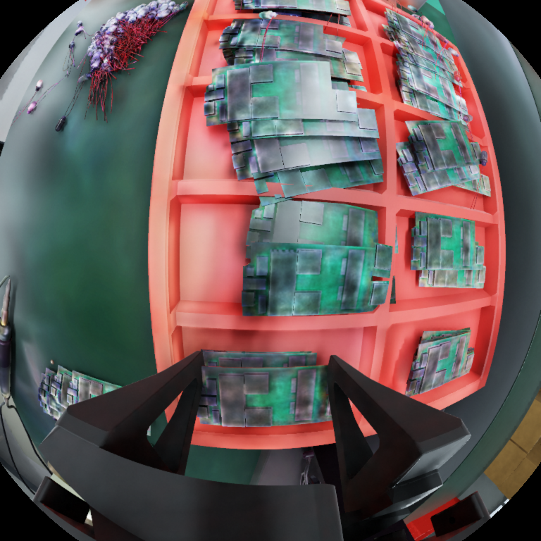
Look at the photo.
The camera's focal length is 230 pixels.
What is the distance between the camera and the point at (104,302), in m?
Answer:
0.132 meters from the camera.
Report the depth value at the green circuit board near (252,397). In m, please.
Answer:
Estimated at 0.107 meters.
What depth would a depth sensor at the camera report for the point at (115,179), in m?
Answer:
0.121 meters.
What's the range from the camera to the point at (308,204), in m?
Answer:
It's about 0.119 meters away.
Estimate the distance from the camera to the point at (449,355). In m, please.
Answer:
Somewhere near 0.121 meters.
